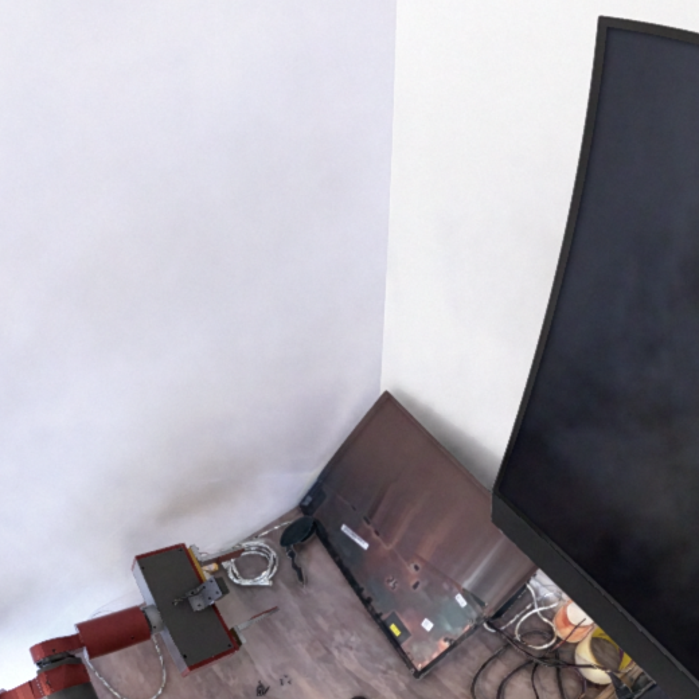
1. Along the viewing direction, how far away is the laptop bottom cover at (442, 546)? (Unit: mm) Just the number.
587
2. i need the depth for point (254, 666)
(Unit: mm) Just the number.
538
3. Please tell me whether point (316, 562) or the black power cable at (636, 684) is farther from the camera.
point (316, 562)
